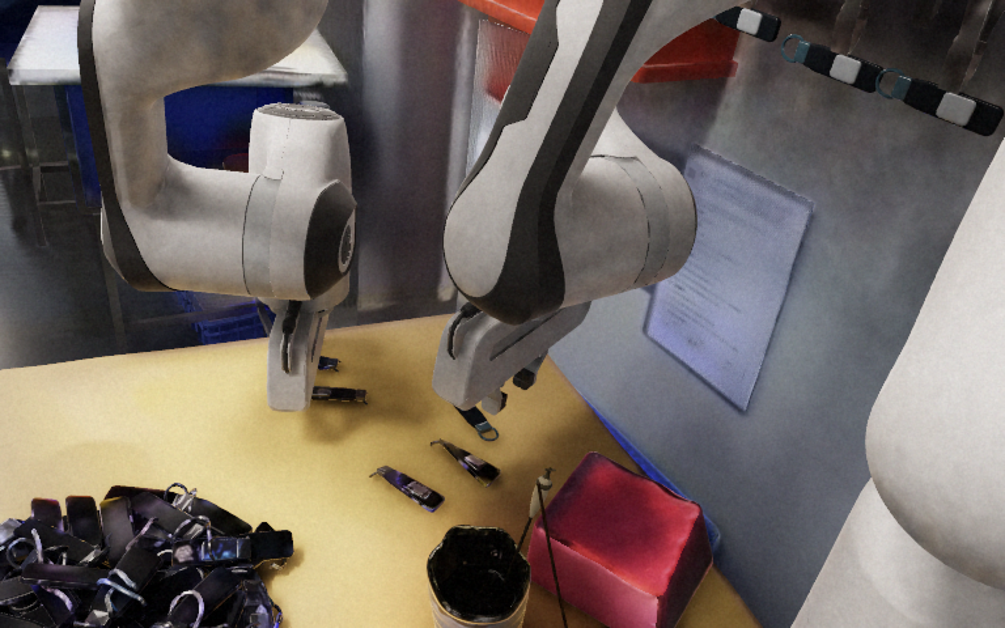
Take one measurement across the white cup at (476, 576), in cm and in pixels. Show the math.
Actual size ≈ 7.1 cm
Opposite edges: (426, 576), (530, 576)
Size in pixels = 530 − 426 = 104 px
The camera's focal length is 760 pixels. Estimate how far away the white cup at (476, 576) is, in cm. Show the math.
Depth = focal length × actual size / size in pixels = 760 × 7.1 / 104 = 51.9 cm
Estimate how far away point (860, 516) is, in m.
0.402
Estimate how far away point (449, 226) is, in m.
0.478
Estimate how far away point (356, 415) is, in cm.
77.5
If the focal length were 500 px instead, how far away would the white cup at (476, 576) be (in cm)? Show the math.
Depth = focal length × actual size / size in pixels = 500 × 7.1 / 104 = 34.1 cm
